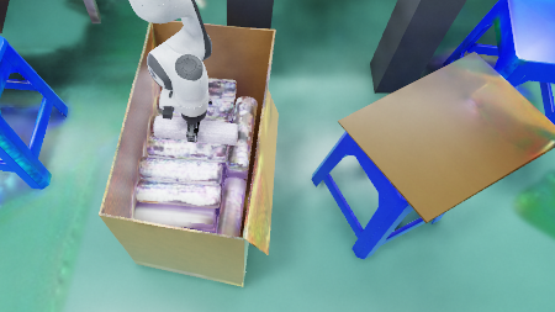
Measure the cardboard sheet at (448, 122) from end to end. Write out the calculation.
Physical span ≈ 35.9 cm
Edge pixels: (422, 77), (487, 187)
Span in the image = √((487 − 422)² + (187 − 77)²) = 128 px
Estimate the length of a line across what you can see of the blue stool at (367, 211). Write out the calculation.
Physical span ≈ 33.2 cm
Edge pixels: (323, 160), (391, 240)
Span in the image = √((391 − 323)² + (240 − 160)²) = 105 px
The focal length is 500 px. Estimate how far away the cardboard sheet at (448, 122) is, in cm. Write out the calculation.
Depth = focal length × physical span / span in the image = 500 × 35.9 / 128 = 140.2 cm
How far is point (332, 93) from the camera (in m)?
1.964
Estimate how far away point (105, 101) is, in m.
1.920
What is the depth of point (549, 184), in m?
1.821
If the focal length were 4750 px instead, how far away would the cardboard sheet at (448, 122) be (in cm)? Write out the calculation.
Depth = focal length × physical span / span in the image = 4750 × 35.9 / 128 = 1332.2 cm
